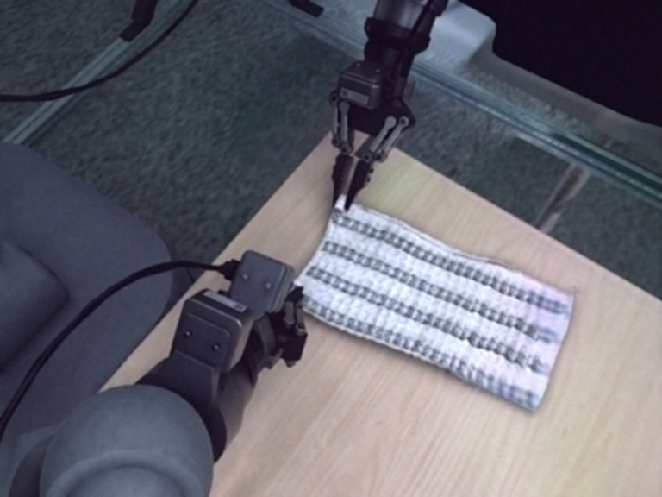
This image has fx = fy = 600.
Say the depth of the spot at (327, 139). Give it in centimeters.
I'd say 73.6 cm.
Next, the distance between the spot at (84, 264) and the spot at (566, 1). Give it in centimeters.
It's about 120.3 cm.
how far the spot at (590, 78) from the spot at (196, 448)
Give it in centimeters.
~149.6 cm
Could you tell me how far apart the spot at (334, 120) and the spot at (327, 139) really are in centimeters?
Around 10.2 cm.
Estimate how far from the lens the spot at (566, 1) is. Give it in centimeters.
140.9 cm, roughly.
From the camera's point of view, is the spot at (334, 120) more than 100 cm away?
No
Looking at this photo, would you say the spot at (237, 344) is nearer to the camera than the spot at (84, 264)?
Yes
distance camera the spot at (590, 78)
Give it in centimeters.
It's 152.7 cm away.
